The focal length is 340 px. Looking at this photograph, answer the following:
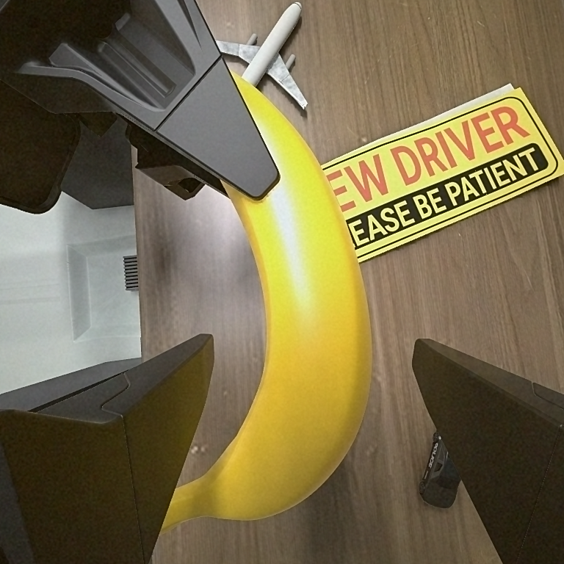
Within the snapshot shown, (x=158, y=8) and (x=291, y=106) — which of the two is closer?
(x=158, y=8)

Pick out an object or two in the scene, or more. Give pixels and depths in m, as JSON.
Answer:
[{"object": "yellow toy banana", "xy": [299, 388], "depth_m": 0.101}, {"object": "white toy airplane", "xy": [280, 73], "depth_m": 0.336}]

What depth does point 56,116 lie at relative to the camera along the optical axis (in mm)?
146

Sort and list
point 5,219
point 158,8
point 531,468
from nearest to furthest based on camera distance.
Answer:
point 531,468 < point 158,8 < point 5,219

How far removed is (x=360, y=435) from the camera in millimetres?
316

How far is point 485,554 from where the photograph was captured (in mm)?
312

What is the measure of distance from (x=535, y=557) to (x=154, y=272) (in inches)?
12.25

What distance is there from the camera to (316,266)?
0.103m

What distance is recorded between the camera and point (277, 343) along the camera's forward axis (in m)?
0.104

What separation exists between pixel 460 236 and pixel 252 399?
0.254 meters

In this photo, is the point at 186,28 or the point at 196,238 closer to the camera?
the point at 186,28

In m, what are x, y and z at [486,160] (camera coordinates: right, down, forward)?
(0.203, -0.121, 0.343)

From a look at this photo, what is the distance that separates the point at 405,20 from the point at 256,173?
375 millimetres

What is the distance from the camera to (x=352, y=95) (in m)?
0.346

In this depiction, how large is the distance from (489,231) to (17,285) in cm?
93.6

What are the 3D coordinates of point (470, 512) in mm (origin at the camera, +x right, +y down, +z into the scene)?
(172, 211, 315)

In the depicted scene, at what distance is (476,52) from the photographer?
1.174ft

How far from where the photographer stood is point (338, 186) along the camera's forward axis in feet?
1.085
